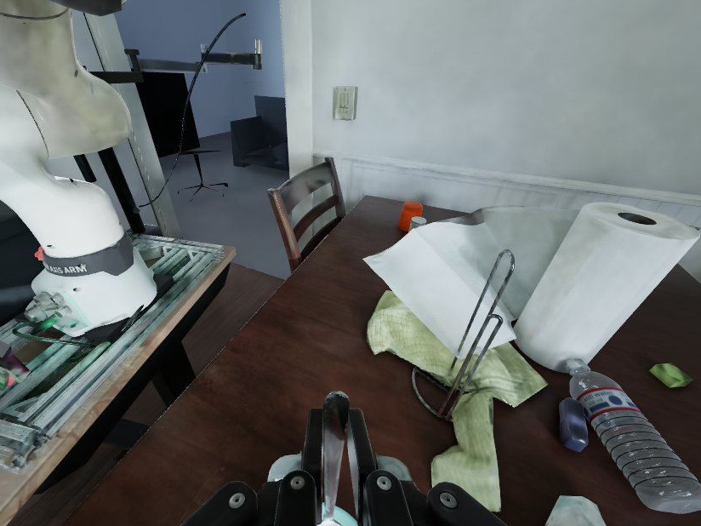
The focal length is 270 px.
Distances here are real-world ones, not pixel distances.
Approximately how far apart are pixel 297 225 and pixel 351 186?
0.458 m

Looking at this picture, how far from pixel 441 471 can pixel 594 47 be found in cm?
107.4

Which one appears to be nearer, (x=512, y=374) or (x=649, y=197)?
(x=512, y=374)

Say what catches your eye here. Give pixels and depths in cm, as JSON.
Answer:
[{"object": "small green block", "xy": [663, 370], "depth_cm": 55.6}, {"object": "chair", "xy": [280, 205], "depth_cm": 71.1}, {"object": "clear plastic bottle", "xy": [637, 437], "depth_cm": 41.3}, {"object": "small rounded block", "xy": [572, 417], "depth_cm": 45.1}, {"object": "wire utensil", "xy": [476, 341], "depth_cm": 34.3}]

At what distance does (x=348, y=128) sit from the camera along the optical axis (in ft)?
3.534

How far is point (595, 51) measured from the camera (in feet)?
2.537

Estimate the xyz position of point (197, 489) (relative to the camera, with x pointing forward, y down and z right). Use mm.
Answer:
(346, 288, -203)

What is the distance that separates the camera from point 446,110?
0.944 meters

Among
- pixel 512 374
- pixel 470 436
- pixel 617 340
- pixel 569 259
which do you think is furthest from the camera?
pixel 617 340

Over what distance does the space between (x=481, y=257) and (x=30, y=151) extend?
2.695 feet

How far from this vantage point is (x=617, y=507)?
0.400 metres

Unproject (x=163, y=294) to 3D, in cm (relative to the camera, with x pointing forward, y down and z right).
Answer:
(55.1, 6.4, -41.8)

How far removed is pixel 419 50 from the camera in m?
0.873

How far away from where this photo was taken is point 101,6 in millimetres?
142

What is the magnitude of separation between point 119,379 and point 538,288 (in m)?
0.754

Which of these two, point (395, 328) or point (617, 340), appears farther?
point (617, 340)

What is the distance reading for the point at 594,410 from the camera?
0.456m

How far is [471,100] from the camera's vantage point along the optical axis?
35.75 inches
